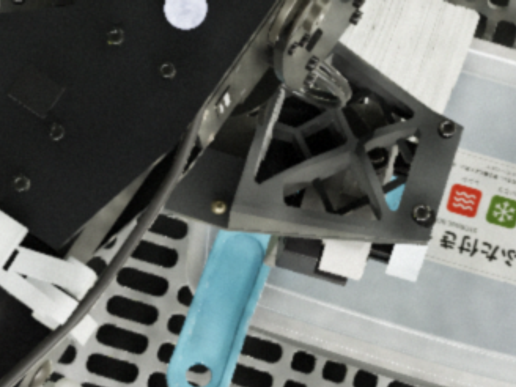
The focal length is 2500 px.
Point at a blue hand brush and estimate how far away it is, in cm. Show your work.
Pixel: (210, 343)
Edges: (190, 307), (248, 327)
Span in pixels = √((248 - 190)² + (327 - 307)²) = 61 px
Actual span ≈ 2.6 cm
Depth = focal length × actual span / span in pixels = 2500 × 2.6 / 61 = 106.6 cm
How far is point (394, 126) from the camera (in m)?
0.768
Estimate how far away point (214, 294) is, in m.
1.052
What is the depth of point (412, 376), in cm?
106.0
